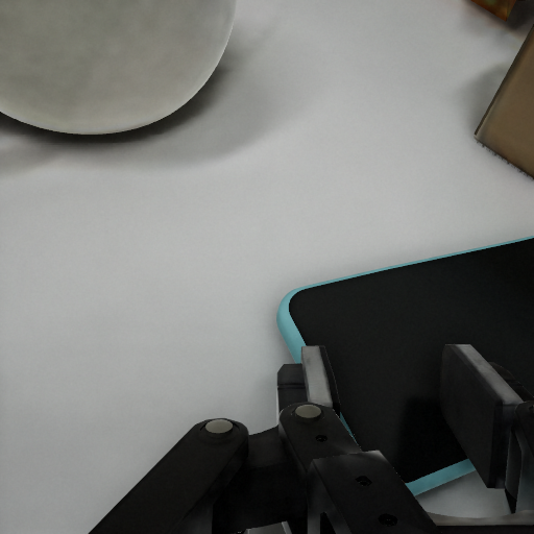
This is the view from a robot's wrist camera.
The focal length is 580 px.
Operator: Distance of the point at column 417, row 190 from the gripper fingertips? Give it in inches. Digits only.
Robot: 4.1
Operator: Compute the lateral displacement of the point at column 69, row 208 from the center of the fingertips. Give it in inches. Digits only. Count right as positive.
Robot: -4.0
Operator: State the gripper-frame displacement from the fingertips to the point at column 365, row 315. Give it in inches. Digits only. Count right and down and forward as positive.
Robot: (-0.1, -0.4, 0.8)
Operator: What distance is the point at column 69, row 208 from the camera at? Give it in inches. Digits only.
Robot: 8.2
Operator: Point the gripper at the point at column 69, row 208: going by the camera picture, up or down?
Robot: up
